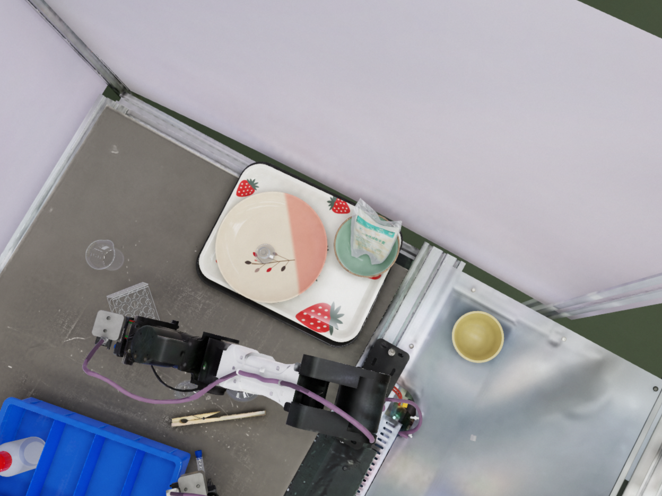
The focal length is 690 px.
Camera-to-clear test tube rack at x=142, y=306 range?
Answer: 1.31 metres
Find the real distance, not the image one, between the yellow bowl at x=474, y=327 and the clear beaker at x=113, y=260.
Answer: 0.69 metres
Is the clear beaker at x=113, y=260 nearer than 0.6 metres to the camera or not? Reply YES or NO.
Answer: NO
